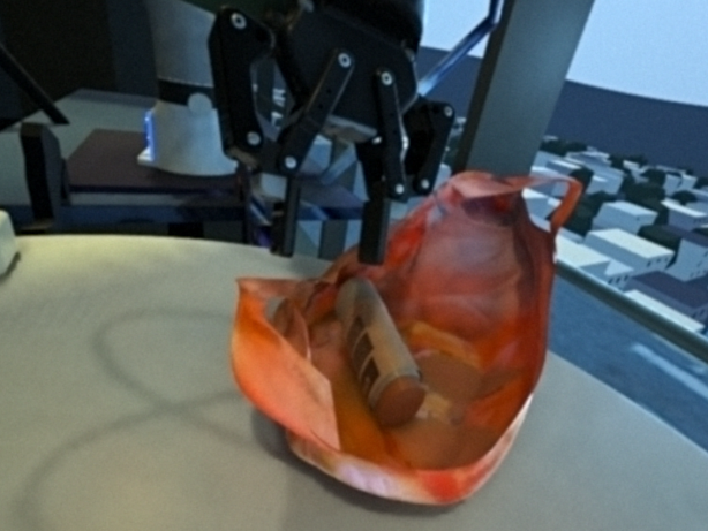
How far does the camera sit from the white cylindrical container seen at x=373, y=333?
24.9 centimetres

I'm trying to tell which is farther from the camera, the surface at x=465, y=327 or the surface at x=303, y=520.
the surface at x=465, y=327

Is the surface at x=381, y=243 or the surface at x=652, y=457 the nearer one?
the surface at x=381, y=243

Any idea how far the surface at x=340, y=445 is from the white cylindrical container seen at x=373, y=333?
7.1 centimetres

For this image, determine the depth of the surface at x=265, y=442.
21.4 centimetres

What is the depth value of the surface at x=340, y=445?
21.9 centimetres

